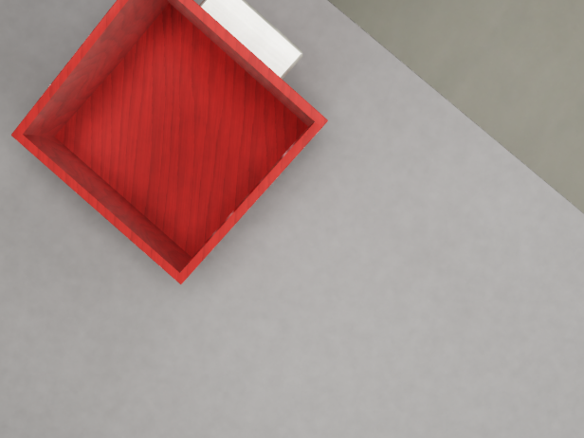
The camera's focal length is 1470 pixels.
* **camera range to the spot at pixel (9,320):** 21.3 inches
* **sensor-to-spot at pixel (116,184) distance:** 21.1 inches
* **the red bin at (136,145) depth from viewpoint:** 21.1 inches
